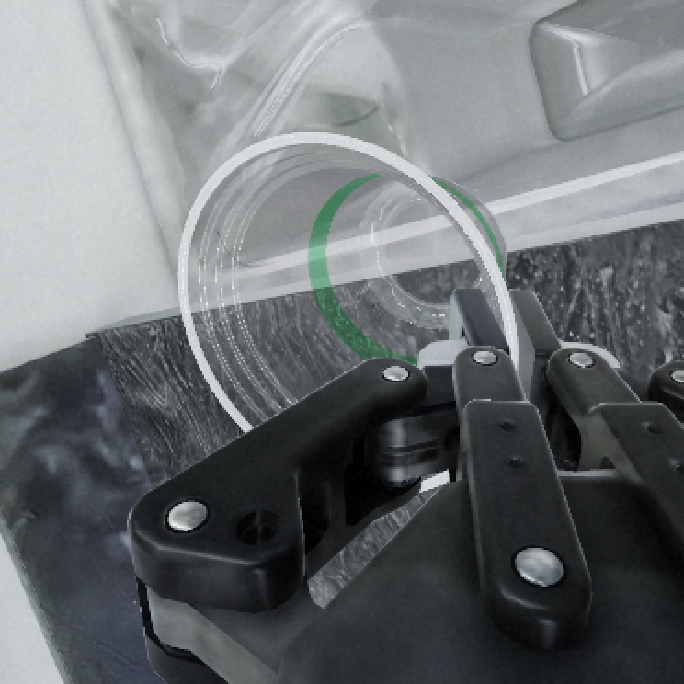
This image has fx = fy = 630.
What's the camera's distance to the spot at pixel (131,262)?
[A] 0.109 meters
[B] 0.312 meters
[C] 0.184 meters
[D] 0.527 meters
D

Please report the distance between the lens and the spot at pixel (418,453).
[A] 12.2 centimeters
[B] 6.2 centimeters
A

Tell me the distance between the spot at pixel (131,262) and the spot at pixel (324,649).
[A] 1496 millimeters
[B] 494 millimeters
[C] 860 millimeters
B

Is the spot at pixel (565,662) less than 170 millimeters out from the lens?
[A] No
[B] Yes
B

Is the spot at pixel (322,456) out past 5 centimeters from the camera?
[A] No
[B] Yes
B

